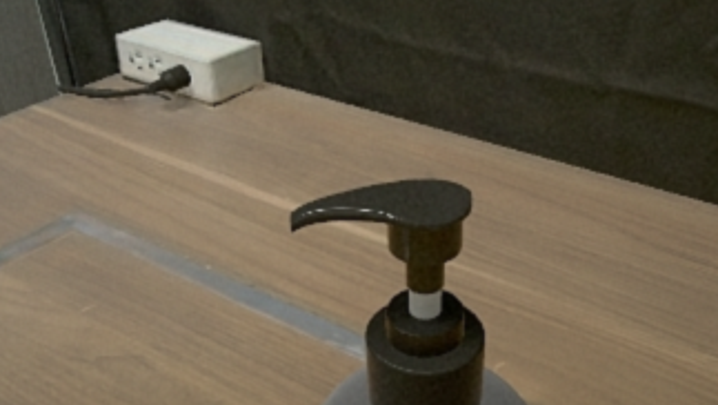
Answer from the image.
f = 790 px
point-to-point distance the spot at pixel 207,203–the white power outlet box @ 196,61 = 8 inches
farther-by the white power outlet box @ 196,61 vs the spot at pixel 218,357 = 11 inches
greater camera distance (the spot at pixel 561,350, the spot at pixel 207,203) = The spot at pixel 207,203
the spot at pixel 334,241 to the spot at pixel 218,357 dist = 5 inches
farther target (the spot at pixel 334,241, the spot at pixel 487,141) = The spot at pixel 487,141
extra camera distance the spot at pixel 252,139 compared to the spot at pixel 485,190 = 4 inches
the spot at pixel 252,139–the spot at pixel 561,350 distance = 14 inches
